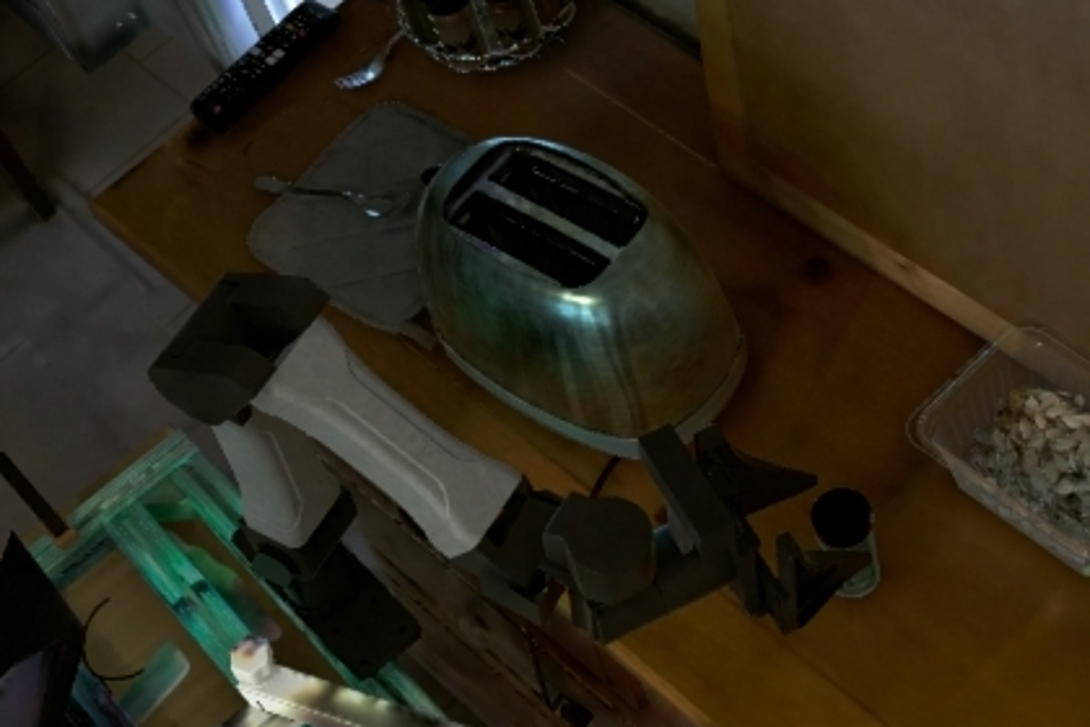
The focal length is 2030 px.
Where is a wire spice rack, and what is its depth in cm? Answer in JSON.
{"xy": [494, 61], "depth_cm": 194.1}
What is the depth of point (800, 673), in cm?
151.3
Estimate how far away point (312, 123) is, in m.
1.945
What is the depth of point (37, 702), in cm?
152.8
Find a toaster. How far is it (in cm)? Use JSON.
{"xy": [580, 276], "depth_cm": 161.4}
